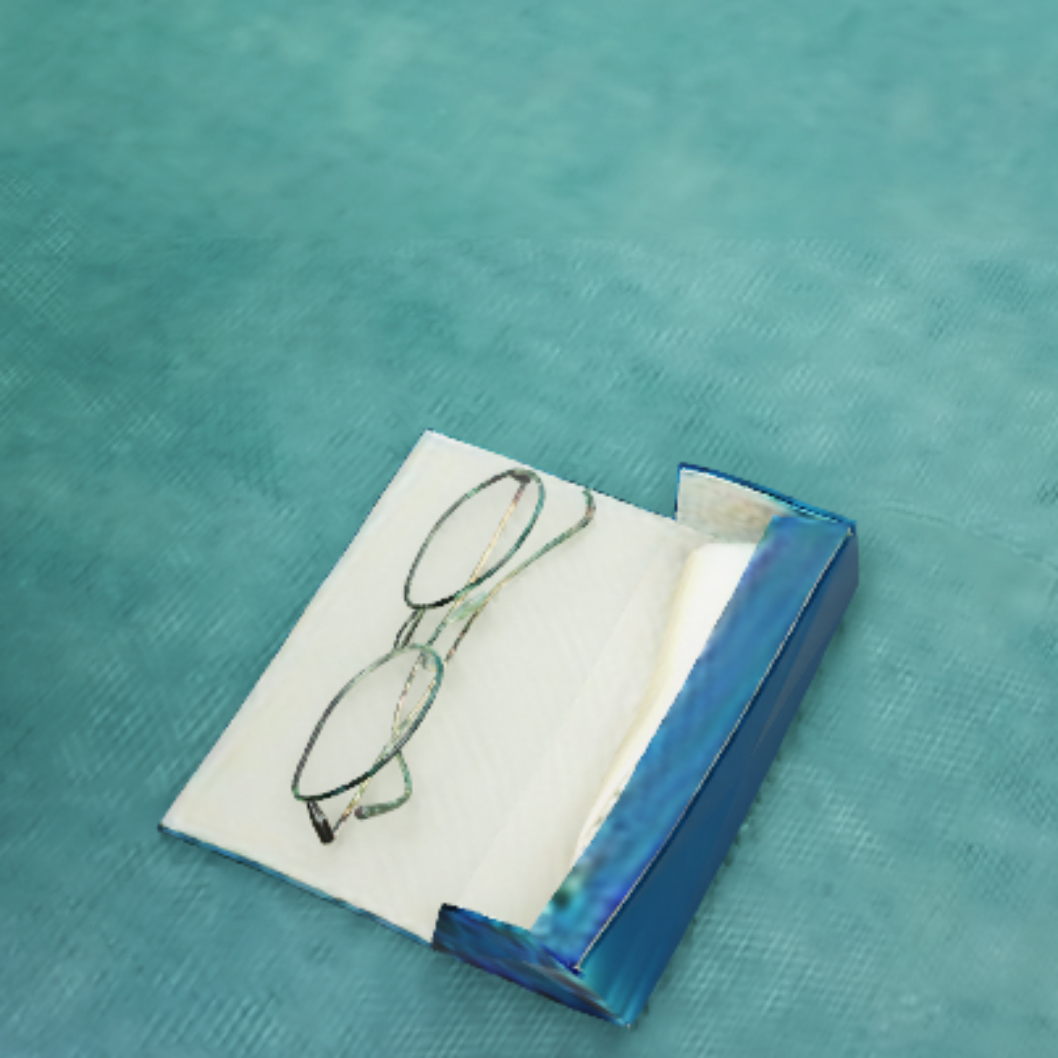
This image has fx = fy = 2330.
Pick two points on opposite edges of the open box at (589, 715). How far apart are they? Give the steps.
True size: about 15.2 cm
Opposite edges: (320, 586), (756, 796)
Size in the image = sqrt((756 - 320)^2 + (796 - 586)^2) = 484 px
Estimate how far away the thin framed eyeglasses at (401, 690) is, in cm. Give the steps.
True size: about 12.3 cm
Opposite edges: (313, 826), (540, 479)
Size in the image = sqrt((540 - 313)^2 + (826 - 479)^2) = 415 px
Distance = focal length * true size / size in the image = 2330 * 12.3 / 415 = 69.1 cm
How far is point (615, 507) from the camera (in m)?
0.741
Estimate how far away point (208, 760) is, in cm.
67.6
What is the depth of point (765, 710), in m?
0.675
